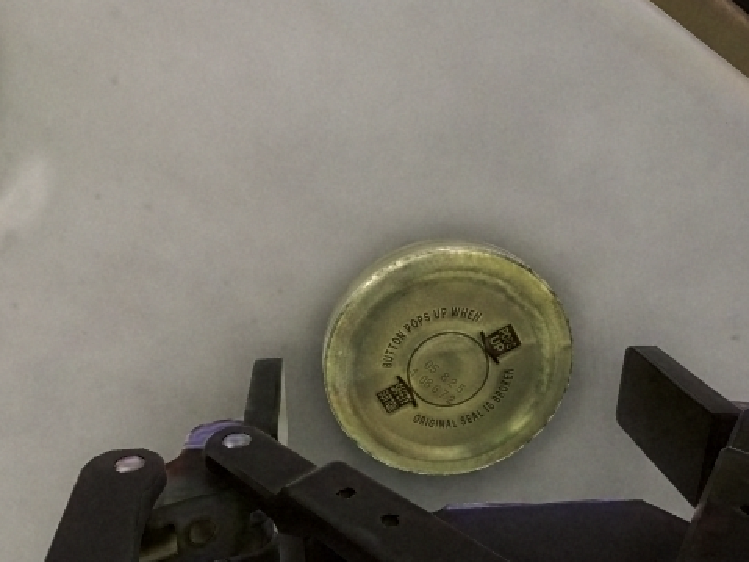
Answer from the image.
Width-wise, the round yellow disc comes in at 0.065 m.
